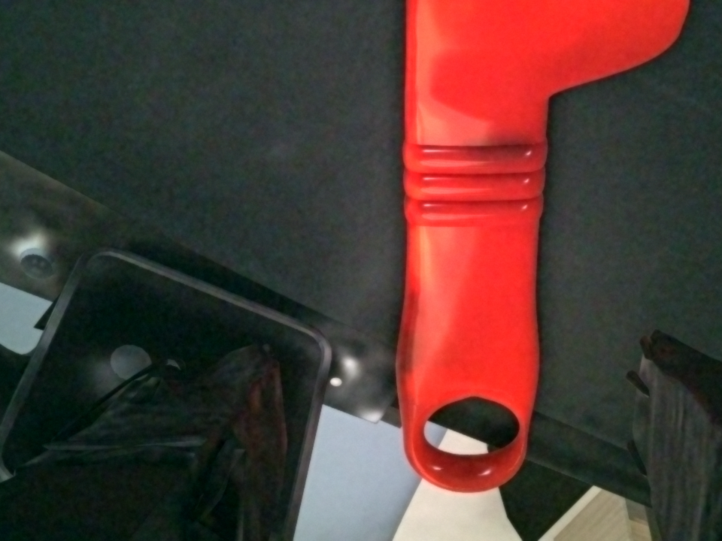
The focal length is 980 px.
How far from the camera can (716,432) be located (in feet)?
0.258

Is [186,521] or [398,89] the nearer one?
[186,521]

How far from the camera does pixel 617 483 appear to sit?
0.661 feet

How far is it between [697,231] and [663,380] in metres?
0.075

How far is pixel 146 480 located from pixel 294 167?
0.306 feet

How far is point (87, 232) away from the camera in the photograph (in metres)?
0.169

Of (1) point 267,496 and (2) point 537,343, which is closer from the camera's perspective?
(1) point 267,496

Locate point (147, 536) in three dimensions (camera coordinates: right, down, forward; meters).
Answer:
(-0.014, 0.018, 0.065)

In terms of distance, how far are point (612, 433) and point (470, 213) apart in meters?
0.064

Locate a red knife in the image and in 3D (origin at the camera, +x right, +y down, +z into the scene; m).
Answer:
(507, 67), at (0.021, -0.029, 0.141)

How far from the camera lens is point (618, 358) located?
0.179m

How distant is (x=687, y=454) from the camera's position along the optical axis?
8.8 centimetres

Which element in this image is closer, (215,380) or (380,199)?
(215,380)

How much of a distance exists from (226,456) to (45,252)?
106 millimetres

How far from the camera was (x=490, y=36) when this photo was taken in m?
0.138

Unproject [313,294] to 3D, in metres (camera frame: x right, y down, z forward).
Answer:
(-0.008, 0.004, 0.173)

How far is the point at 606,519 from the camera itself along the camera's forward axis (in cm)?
129.1

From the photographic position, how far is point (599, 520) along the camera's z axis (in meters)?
1.307
